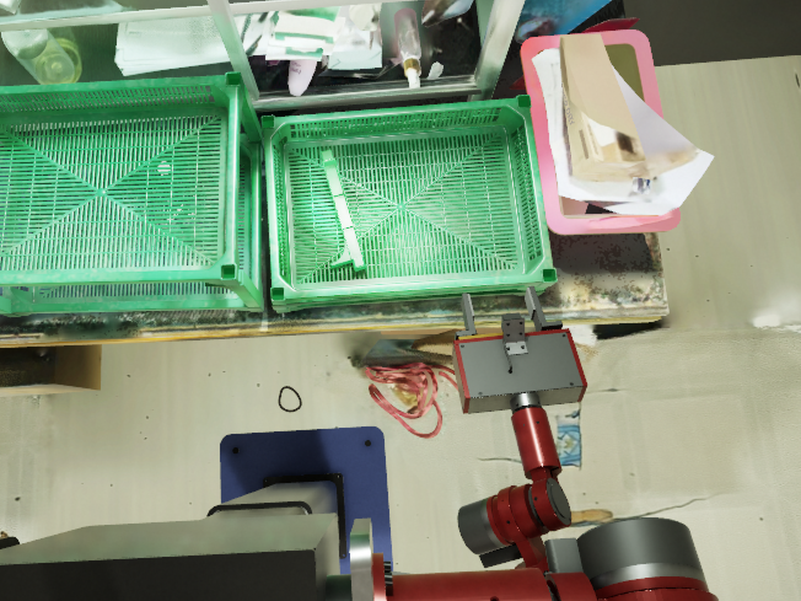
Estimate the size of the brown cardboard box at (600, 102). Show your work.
Actual size: about 19.7 cm
Edge pixels: (592, 34), (610, 173)
Size in pixels = sqrt((610 - 592)^2 + (173 - 34)^2) = 140 px
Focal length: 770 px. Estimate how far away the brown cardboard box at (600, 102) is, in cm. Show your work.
Depth = focal length * actual size / size in pixels = 770 * 19.7 / 140 = 108.3 cm
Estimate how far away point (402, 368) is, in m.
1.998
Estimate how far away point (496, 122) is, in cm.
122.2
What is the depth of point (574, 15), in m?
1.256
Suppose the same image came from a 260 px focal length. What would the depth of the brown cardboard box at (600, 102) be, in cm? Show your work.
Depth = focal length * actual size / size in pixels = 260 * 19.7 / 140 = 36.6 cm
